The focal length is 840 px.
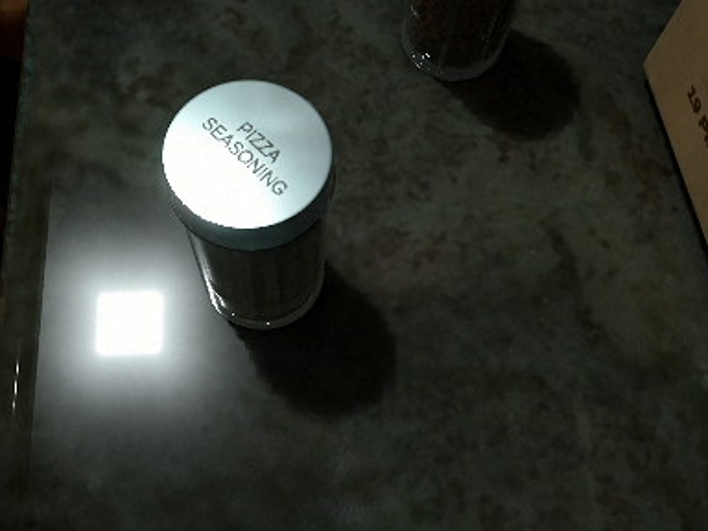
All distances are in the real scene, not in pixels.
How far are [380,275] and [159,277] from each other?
3.05 inches

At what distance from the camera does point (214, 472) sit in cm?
27.2

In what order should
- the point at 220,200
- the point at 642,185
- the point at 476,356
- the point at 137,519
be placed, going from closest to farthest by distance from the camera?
the point at 220,200, the point at 137,519, the point at 476,356, the point at 642,185

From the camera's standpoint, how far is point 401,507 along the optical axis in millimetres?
271

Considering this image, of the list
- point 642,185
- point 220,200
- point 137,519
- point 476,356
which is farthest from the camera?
point 642,185

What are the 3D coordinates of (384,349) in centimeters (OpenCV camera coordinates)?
(1.1, 2.9, 29.0)

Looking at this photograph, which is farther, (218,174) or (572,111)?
(572,111)

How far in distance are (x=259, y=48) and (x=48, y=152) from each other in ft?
0.291

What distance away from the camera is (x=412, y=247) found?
30.4 centimetres

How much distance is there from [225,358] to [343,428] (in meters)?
0.046

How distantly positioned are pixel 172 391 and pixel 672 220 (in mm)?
192

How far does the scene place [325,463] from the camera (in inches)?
10.81

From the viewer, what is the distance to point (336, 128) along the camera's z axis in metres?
0.320

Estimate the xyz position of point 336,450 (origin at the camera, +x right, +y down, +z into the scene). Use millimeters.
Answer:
(-6, 61, 276)

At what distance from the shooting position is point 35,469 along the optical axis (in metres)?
0.269

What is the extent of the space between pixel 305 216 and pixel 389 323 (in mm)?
91

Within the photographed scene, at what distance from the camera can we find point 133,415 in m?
0.277

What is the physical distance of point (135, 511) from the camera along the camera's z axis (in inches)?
10.48

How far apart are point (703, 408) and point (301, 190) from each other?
16.9cm

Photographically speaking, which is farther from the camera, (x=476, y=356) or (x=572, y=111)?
(x=572, y=111)

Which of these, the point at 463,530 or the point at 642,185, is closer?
the point at 463,530

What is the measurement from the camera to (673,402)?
28.8 centimetres

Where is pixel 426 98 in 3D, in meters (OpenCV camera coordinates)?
(0.028, -0.065, 0.327)
